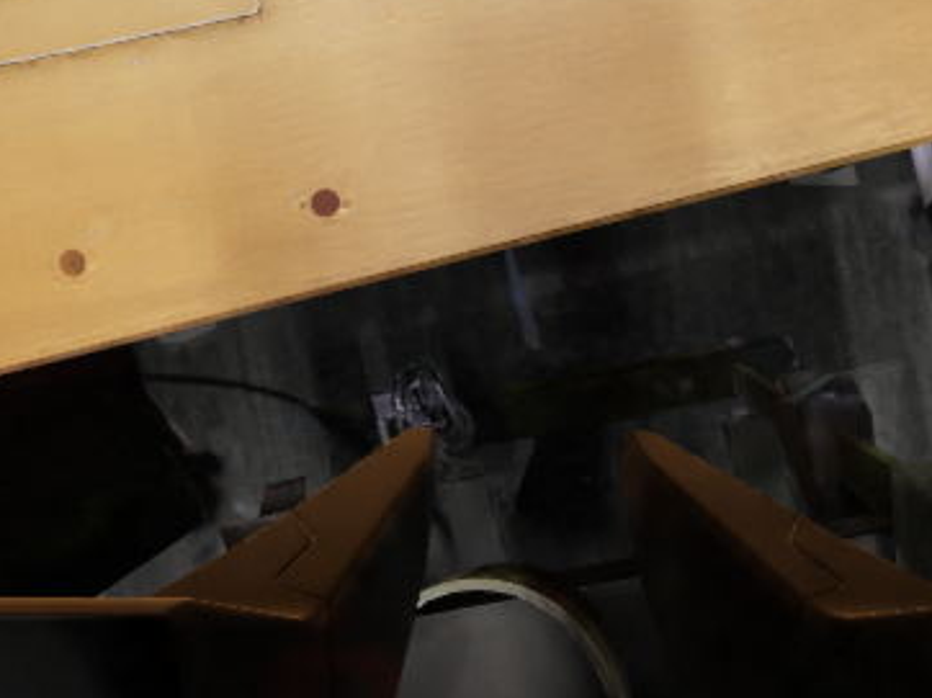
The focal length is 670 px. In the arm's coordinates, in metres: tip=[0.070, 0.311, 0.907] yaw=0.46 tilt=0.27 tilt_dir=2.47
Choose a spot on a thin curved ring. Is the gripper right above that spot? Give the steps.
Thin curved ring: at (596, 642)
Spot straight below the gripper: (561, 295)
Error right in the picture ~ 0.017 m
Error up in the picture ~ -0.076 m
Picture right, in the arm's axes = (cos(yaw), sin(yaw)) = (cos(0.46), sin(0.46)) = (0.896, 0.444)
Picture up, in the arm's axes = (-sin(yaw), cos(yaw)) = (-0.444, 0.896)
Move = error right * picture right + error up * picture up = 0.017 * (0.896, 0.444) + (-0.076) * (-0.444, 0.896) = (0.049, -0.061) m
Goal = tip + move = (0.070, 0.311) + (0.049, -0.061) = (0.119, 0.250) m
Length of the move = sqrt(0.049**2 + (-0.061)**2) = 0.078 m
Lined up (within 0.02 m)? 0.078 >= 0.02, so no
